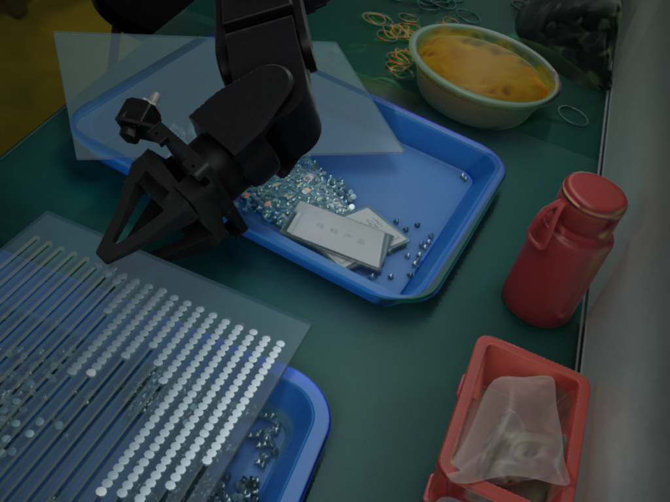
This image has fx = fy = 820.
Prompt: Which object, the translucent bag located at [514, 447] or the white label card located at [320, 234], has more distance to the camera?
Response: The white label card is the farther one.

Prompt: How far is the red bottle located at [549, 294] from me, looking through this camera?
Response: The red bottle located at [549, 294] sits about 737 mm away.

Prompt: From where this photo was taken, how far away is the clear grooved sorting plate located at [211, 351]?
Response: It's about 567 mm away.

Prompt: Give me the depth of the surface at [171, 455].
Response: Estimated at 495 mm.

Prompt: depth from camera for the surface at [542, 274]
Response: 731 mm from the camera.

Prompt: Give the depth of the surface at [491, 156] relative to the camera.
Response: It's about 914 mm away.

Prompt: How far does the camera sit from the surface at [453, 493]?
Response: It's about 582 mm away.

